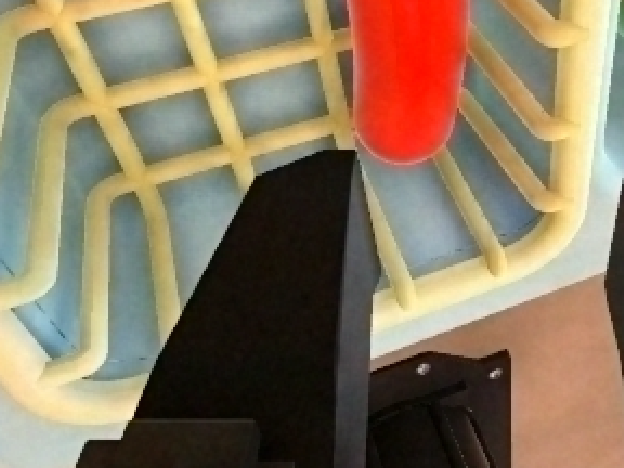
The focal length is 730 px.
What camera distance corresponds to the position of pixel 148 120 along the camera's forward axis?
199 millimetres

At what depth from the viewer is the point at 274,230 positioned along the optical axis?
0.281 ft

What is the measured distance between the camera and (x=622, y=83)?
212 millimetres

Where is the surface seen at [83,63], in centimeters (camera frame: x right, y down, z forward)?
(-4.8, -3.8, 17.3)

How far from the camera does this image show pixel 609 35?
0.466 ft

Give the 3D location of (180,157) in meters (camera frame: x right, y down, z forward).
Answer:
(-0.032, -0.021, 0.201)

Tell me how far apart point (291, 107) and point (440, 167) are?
0.044 metres

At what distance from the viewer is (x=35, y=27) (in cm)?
16.4

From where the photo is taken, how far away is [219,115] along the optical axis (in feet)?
0.624

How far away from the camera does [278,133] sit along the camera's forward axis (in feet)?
0.658

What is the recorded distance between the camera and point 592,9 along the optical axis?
127 millimetres

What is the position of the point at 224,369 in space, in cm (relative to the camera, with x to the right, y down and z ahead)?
(-0.8, 1.3, 7.6)

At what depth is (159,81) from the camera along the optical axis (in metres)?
0.181

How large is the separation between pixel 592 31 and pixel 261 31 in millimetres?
87
